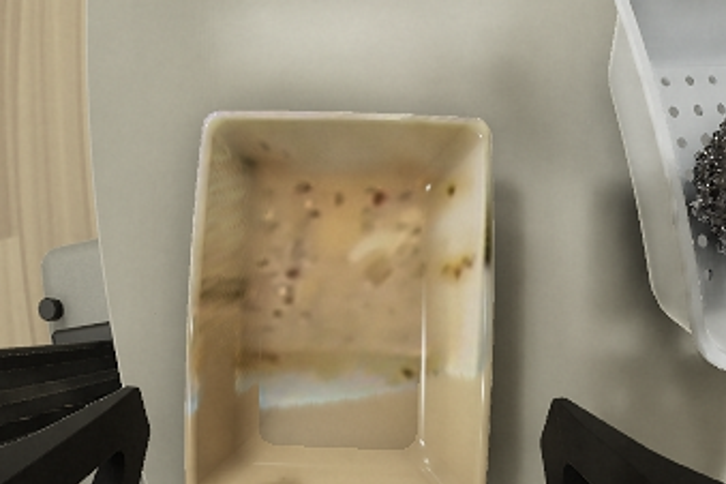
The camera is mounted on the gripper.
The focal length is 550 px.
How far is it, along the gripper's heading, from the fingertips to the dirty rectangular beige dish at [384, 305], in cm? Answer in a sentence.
The gripper's remaining advance to be level with the dirty rectangular beige dish at [384, 305] is 5.3 centimetres.
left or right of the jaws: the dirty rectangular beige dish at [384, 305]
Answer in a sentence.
Relative to my fingers, the dirty rectangular beige dish at [384, 305] is on my right.
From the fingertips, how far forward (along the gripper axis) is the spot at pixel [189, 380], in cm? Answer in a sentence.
Depth-wise, along the approach, the spot at pixel [189, 380] lies in front of the fingers by 2.6 centimetres.
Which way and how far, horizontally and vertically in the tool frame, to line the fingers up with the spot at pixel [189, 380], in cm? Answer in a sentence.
The in-plane displacement from the gripper axis to the spot at pixel [189, 380] amounts to 4.3 centimetres left and 1.1 centimetres down.
